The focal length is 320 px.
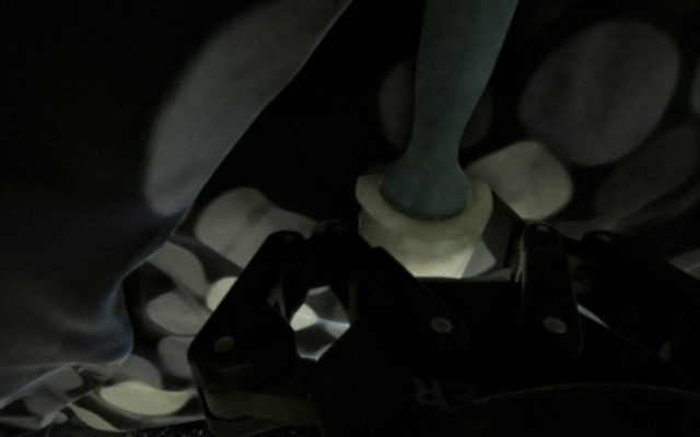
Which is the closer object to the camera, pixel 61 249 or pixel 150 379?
pixel 61 249

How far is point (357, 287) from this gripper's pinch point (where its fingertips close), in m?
0.083

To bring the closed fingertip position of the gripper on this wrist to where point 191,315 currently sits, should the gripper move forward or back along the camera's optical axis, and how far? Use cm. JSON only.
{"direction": "forward", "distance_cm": 7.5}

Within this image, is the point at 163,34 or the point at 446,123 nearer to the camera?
the point at 163,34

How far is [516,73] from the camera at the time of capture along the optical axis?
0.374 ft

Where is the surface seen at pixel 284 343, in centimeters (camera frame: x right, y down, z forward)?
(-1.5, 2.8, 7.3)

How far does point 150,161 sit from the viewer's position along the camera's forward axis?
0.080 m

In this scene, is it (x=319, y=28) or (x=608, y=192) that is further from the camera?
(x=608, y=192)

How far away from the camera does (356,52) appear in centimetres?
11.0

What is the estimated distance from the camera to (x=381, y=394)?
2.52 inches

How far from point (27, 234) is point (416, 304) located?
11.5cm

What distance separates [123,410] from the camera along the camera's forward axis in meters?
0.342

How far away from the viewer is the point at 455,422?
0.040 metres

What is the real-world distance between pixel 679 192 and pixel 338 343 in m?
0.179

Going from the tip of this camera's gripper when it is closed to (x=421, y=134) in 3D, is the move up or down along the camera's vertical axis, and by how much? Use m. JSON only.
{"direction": "up", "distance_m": 0.025}

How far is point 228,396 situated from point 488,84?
0.416 feet

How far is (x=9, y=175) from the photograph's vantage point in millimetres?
76

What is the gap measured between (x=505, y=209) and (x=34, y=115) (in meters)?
0.150

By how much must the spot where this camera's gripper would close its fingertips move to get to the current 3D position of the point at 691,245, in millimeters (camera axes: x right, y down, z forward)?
(151, 22, 6)

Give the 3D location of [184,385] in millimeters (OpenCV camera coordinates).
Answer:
(-163, 164, 317)

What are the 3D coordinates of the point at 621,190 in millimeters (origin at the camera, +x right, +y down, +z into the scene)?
(121, -12, 144)

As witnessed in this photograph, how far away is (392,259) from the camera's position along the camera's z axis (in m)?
0.094

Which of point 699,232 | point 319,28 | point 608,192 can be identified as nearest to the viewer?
point 319,28

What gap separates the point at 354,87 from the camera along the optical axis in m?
0.115

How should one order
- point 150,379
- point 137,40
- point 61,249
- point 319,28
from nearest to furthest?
1. point 137,40
2. point 319,28
3. point 61,249
4. point 150,379

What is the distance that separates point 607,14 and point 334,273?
122 millimetres

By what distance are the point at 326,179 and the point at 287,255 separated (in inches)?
2.12
